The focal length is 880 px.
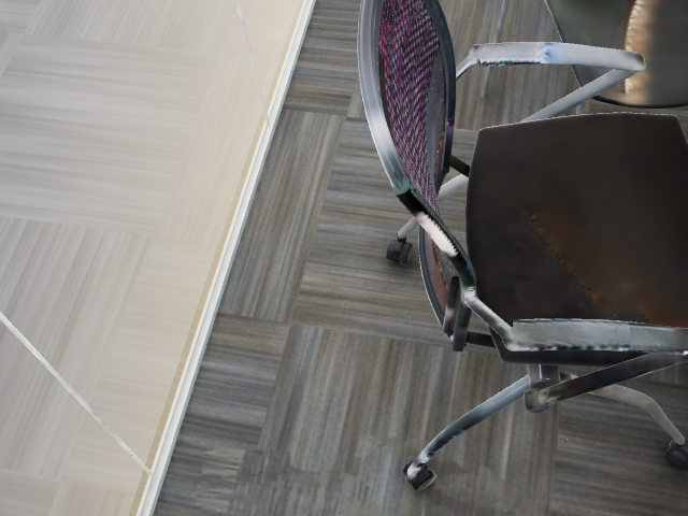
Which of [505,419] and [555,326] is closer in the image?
[555,326]

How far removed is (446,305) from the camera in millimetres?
1365

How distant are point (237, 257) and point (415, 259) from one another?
42.5cm

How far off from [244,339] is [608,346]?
0.980 metres

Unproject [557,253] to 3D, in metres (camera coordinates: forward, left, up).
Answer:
(1.431, -0.349, 0.008)

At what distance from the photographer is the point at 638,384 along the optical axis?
6.049 ft

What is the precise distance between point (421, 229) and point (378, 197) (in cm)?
62.5

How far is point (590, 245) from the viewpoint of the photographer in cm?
143.2

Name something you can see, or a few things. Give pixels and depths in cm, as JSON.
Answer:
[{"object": "chair", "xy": [567, 276], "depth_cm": 140.6}]

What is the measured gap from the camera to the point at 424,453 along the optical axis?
1652mm

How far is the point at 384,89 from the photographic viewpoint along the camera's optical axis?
1.118m

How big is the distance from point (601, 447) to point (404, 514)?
1.389 ft

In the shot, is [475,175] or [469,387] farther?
[469,387]

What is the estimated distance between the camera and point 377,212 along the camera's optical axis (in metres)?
2.122

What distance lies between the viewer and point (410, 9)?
1.250m

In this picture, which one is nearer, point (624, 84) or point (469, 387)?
point (624, 84)

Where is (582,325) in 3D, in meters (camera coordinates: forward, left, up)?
(1.209, -0.329, -0.093)

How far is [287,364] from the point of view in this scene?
6.357 feet
